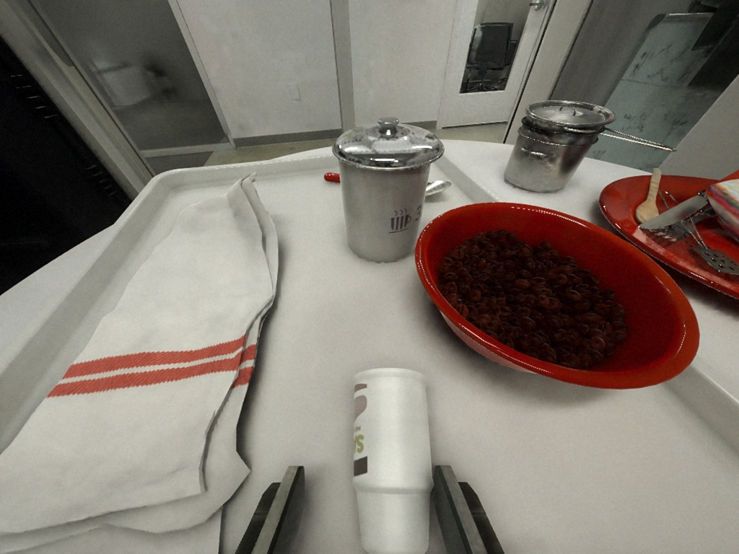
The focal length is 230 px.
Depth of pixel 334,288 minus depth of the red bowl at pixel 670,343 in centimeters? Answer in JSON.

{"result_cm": 9.9}

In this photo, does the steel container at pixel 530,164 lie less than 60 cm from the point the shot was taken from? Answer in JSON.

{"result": true}

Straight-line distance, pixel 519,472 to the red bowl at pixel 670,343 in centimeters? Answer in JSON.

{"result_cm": 10.5}

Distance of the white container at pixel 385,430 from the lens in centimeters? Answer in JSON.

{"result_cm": 11.1}

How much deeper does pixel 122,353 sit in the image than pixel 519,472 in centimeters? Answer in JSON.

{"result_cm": 4.4}

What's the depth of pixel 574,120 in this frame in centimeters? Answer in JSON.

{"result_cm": 28.8}

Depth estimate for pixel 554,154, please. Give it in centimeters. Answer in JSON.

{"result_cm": 30.3}

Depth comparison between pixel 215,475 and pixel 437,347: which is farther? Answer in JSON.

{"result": "pixel 437,347"}

